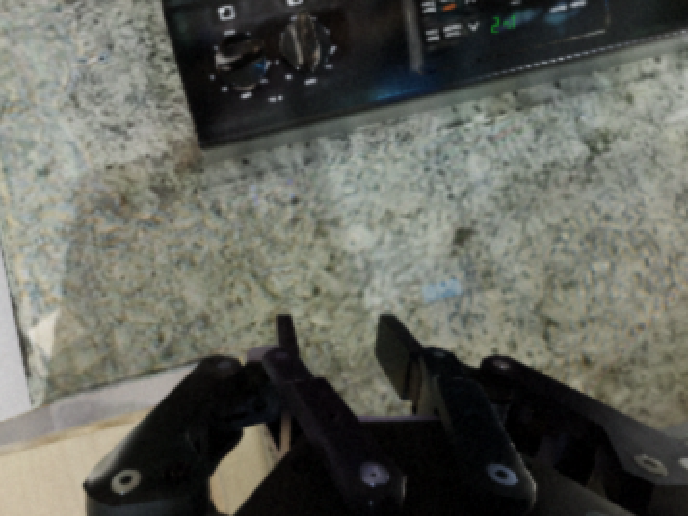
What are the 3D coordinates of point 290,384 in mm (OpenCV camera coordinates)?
(-16, 34, 96)

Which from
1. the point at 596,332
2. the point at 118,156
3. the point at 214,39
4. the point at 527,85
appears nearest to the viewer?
the point at 214,39

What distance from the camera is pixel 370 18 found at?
447 millimetres

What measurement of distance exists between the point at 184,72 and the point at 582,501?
0.462 metres

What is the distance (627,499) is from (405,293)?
1.335 feet

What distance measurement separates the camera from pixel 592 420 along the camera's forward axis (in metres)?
0.106

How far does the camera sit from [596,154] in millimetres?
576

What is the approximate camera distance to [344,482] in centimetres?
6.8

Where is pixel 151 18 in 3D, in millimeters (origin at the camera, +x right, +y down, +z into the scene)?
(-271, -324, 502)

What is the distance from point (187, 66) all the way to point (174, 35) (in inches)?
1.28

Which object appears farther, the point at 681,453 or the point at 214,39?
the point at 214,39

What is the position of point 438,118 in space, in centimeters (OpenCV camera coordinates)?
(11.2, -18.1, 54.7)

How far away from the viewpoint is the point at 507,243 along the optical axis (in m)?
0.532

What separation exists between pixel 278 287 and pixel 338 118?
0.213m

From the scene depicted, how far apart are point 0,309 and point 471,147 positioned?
25.69 inches

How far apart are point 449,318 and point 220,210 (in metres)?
0.324

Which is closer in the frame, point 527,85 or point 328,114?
point 328,114

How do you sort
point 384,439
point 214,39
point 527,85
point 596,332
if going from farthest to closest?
point 527,85
point 596,332
point 214,39
point 384,439

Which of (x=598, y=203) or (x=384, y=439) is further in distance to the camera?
(x=598, y=203)

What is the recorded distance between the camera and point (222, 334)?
44.4 cm

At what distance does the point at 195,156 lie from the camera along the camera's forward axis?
479mm

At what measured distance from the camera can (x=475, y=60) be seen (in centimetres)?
48.2

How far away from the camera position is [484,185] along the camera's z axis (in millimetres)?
541
